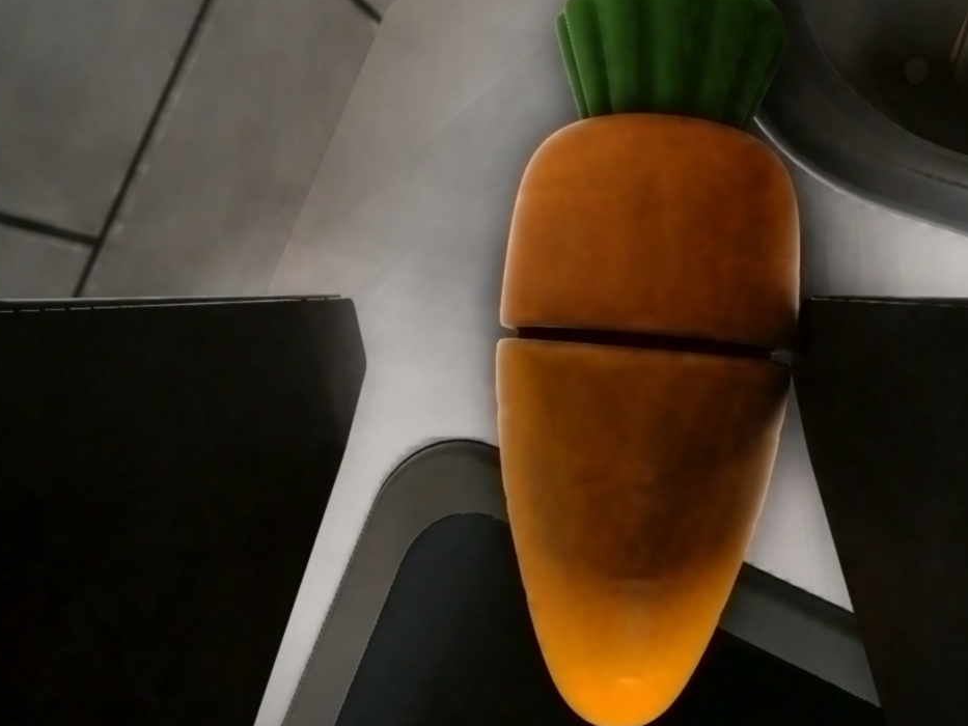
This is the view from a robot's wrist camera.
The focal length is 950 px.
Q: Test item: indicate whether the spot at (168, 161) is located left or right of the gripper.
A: left
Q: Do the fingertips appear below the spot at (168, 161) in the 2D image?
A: Yep
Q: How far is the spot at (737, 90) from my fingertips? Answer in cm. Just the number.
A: 3.5
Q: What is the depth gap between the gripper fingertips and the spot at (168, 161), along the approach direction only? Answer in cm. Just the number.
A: 2.6
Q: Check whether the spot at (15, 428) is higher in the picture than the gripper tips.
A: Nope
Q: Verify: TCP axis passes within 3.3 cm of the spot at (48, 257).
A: Nope
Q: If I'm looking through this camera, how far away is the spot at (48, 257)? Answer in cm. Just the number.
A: 11.8
